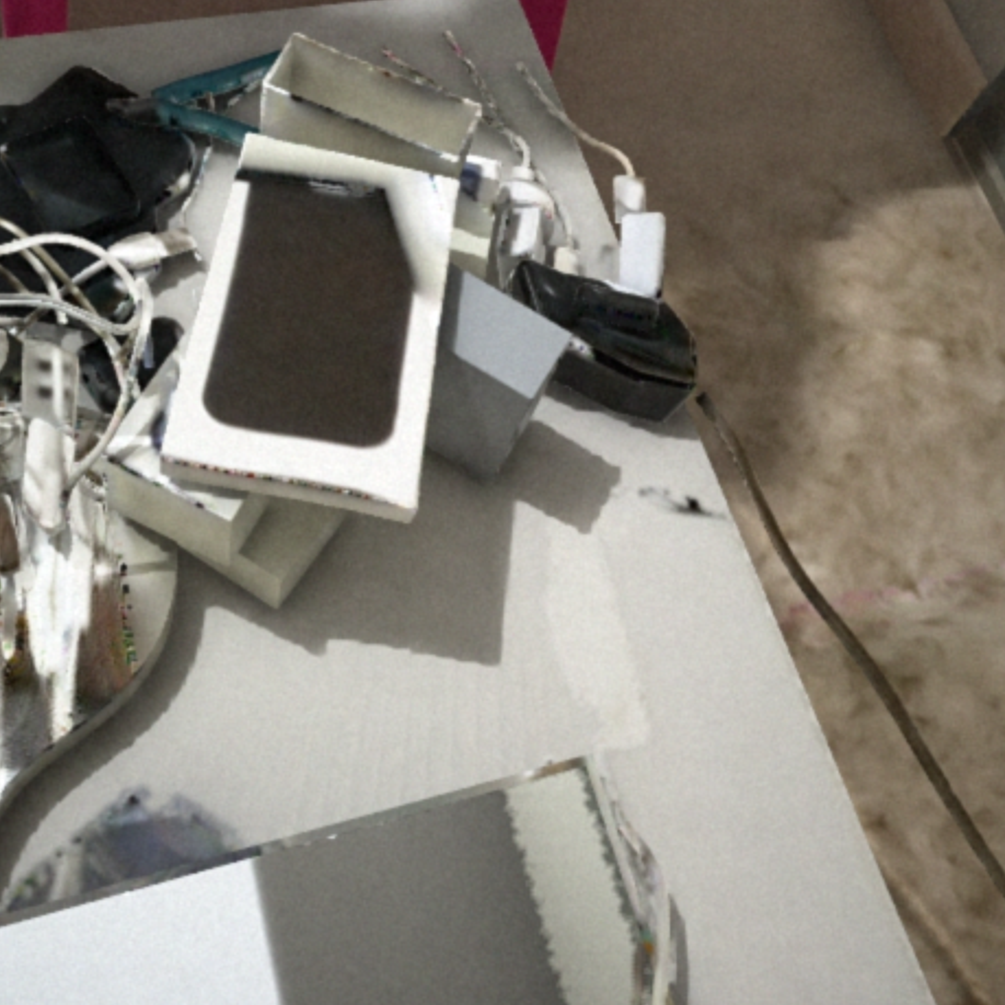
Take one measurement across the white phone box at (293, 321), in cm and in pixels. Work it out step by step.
True size ≈ 8.9 cm
Opposite edges: (199, 303), (435, 348)
Size in pixels = √((435 − 199)² + (348 − 303)²) = 240 px
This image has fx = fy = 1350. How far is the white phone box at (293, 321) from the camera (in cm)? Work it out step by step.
Distance = focal length × true size ÷ size in pixels = 1350 × 8.9 ÷ 240 = 50.1 cm
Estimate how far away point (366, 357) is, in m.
0.502
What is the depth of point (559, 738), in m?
0.557
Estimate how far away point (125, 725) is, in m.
0.525
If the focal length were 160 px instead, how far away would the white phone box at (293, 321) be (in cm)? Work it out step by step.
Distance = focal length × true size ÷ size in pixels = 160 × 8.9 ÷ 240 = 5.9 cm
